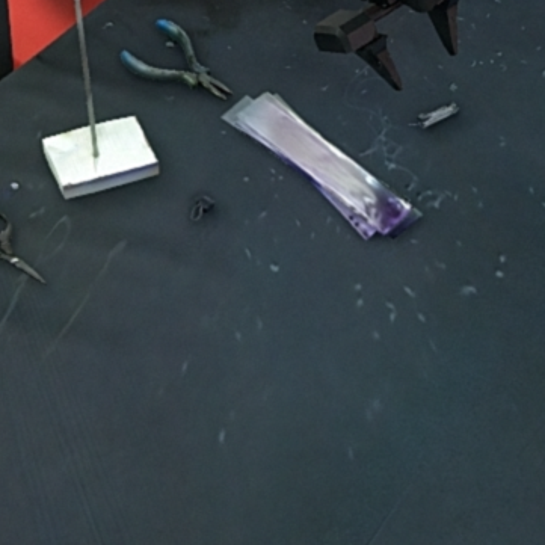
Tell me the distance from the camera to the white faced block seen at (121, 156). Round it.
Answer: 2.9m
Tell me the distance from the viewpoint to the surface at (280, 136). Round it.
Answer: 2.9m
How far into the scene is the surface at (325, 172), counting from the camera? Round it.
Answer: 2.9m
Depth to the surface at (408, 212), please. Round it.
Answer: 2.8m
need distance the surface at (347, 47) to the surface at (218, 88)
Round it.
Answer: 0.2m
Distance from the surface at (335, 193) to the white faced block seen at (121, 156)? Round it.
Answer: 0.2m
